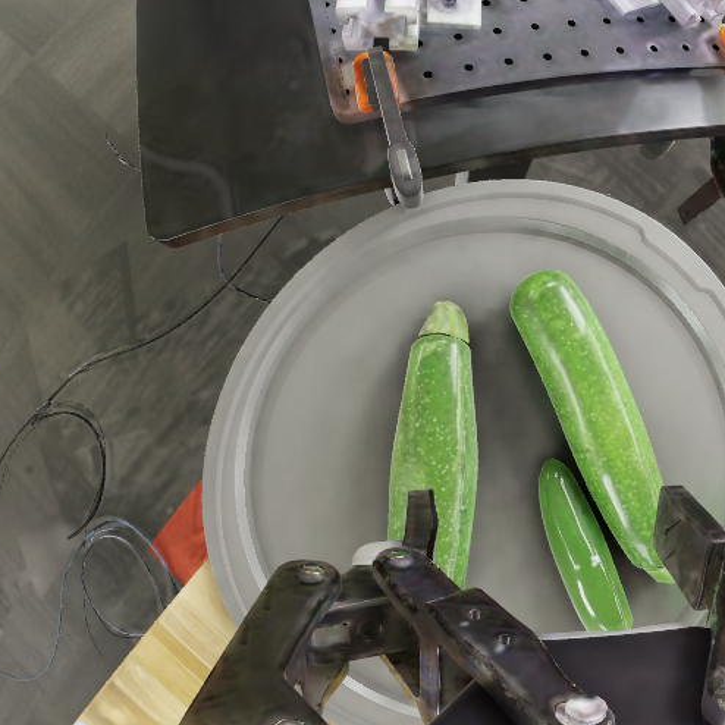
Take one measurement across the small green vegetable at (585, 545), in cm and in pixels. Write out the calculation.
True span ≈ 2.9 cm
Endpoints: (554, 558), (604, 538)
Span in pixels = sqrt((604 - 554)^2 + (558 - 538)^2) = 54 px
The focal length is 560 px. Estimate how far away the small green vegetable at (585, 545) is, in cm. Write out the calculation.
Depth = focal length * true span / span in pixels = 560 * 2.9 / 54 = 30.1 cm
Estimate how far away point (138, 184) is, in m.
1.091
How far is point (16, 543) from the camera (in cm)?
108.4
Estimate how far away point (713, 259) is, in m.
1.066
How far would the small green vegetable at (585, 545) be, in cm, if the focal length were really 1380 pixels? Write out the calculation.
Depth = focal length * true span / span in pixels = 1380 * 2.9 / 54 = 74.1 cm
